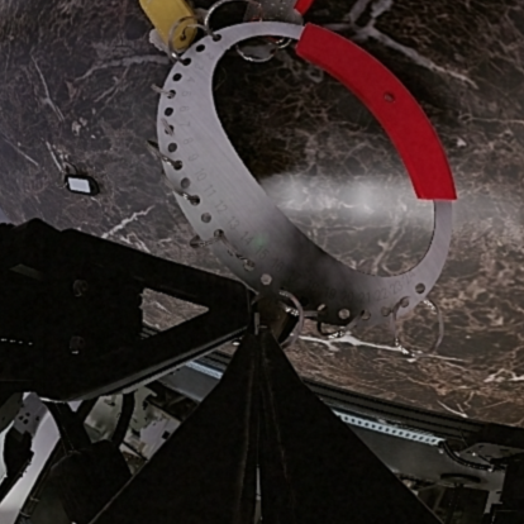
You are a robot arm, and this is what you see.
The sideways correction needed to align the end effector with the surface at <517, 253> is 13 centimeters to the right.
The approach-axis offset between the TCP and the keyring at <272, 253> is 2 centimeters.
The side of the gripper that the surface at <101, 168> is on is the left.
Looking down the gripper's axis, the fingertips are behind the surface at <517, 253> by 3 centimeters.
To line the gripper up with the surface at <449, 368>, it needs to move 16 centimeters to the right.
